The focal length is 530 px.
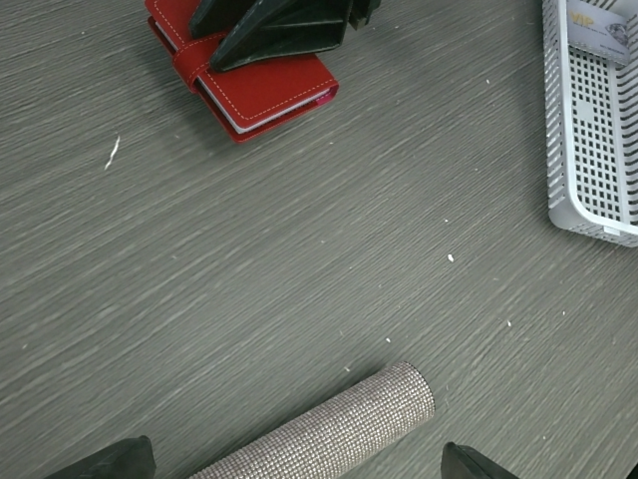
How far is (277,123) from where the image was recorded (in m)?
0.333

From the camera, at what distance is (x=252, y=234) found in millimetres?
350

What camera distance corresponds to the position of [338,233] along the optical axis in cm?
36.6

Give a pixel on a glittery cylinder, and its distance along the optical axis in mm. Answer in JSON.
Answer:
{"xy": [323, 451], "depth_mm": 274}

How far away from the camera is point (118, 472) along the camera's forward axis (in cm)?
11.1

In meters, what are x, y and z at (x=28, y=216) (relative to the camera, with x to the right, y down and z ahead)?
(-0.171, -0.014, 0.317)

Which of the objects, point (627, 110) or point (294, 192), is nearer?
point (294, 192)

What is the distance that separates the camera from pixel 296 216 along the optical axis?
36.3 centimetres

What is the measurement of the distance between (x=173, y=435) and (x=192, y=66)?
210 millimetres

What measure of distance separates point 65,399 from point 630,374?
0.381m

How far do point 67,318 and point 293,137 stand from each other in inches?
7.44

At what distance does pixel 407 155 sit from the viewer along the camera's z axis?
0.405 meters

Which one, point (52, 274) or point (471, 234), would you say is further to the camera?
point (471, 234)

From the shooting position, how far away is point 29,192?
0.322 m

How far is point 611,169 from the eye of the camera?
1.486ft

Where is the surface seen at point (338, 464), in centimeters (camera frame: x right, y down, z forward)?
(1.0, 11.7, 27.7)

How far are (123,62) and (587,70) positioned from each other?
406 mm

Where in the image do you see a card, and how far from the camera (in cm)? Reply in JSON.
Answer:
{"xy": [582, 16], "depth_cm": 49.4}
